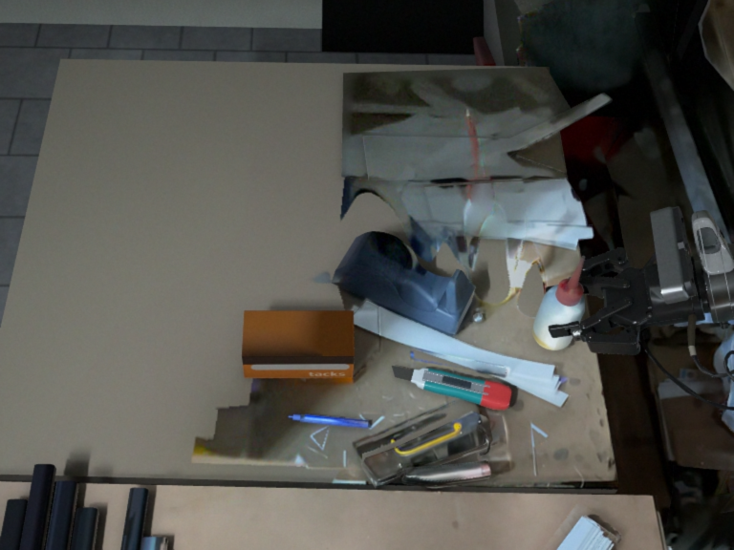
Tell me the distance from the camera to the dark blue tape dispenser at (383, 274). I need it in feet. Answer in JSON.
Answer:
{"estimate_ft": 4}
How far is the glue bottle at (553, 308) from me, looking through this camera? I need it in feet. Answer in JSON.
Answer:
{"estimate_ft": 4}
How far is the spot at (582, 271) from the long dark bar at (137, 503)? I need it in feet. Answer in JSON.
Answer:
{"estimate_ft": 2}
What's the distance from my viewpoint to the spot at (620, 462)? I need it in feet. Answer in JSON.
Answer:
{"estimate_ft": 6}
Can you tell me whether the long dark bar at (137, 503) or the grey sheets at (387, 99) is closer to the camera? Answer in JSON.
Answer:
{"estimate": "long dark bar"}
